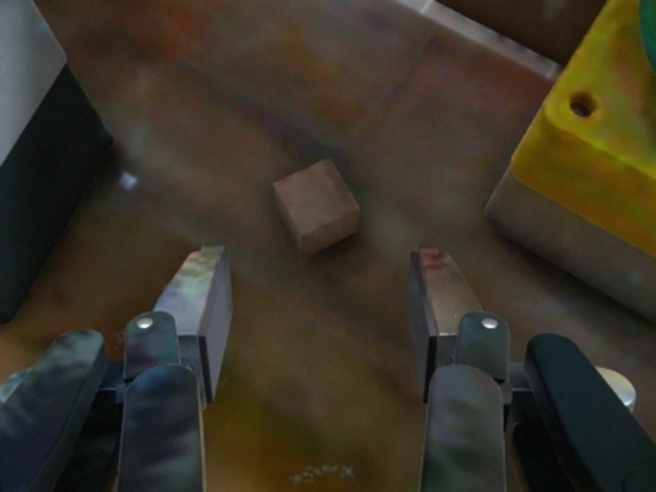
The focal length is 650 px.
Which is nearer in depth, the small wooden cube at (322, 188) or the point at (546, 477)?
The point at (546, 477).

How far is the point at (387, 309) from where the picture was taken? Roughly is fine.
20 cm.

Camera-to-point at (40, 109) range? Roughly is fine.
18 cm.

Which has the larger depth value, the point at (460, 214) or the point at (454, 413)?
The point at (460, 214).

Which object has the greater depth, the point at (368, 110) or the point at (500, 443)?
The point at (368, 110).

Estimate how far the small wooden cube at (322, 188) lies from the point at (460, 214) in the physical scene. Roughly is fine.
5 cm.

